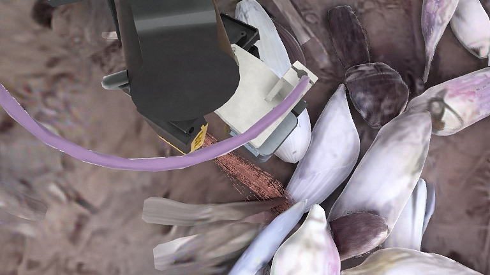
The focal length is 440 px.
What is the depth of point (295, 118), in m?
0.323
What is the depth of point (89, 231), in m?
0.450
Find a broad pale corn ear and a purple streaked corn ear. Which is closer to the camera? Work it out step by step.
Broad pale corn ear: at (385, 192), depth ≈ 40.0 cm
Purple streaked corn ear: at (457, 105), depth ≈ 44.7 cm
Comparison: 40.0 < 44.7
Closer to the camera: broad pale corn ear
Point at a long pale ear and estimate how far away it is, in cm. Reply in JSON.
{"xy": [277, 233], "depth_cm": 40.2}
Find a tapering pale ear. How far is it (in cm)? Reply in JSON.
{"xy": [334, 142], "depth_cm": 45.3}
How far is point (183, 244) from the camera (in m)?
0.410
